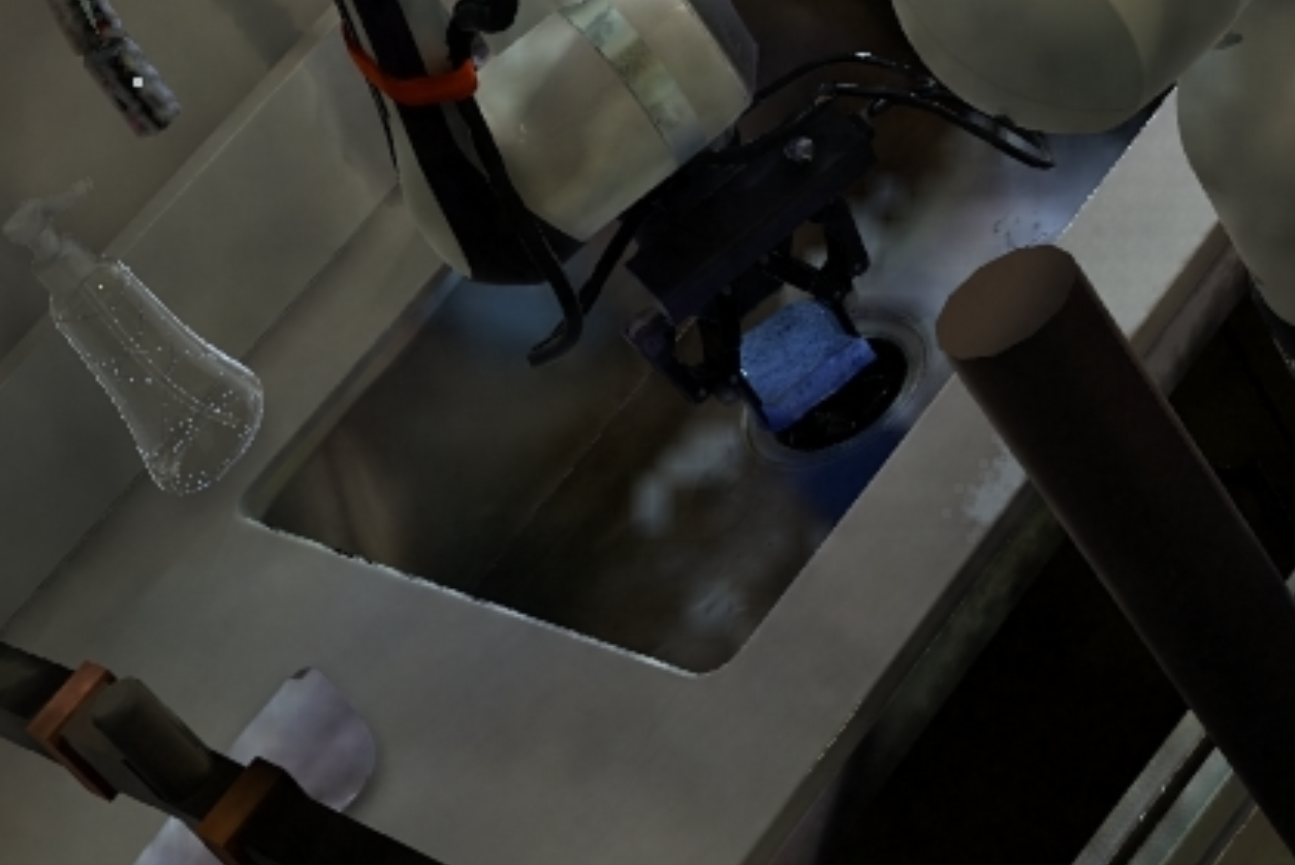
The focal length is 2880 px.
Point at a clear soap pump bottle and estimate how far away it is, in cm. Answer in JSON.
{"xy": [150, 364], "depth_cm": 157.8}
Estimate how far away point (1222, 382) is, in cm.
135.5
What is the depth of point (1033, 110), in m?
0.887
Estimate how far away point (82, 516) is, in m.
1.648
